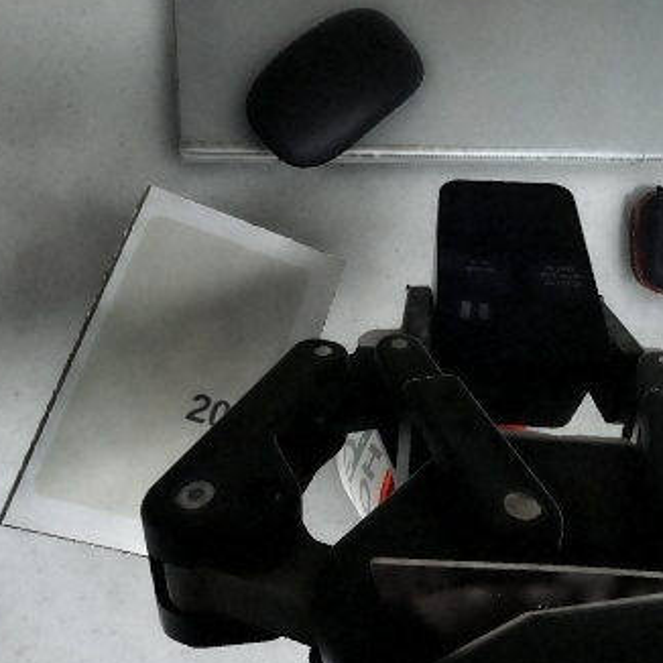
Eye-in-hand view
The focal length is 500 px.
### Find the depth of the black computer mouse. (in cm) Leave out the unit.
26.0

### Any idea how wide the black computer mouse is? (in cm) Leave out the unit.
6.0

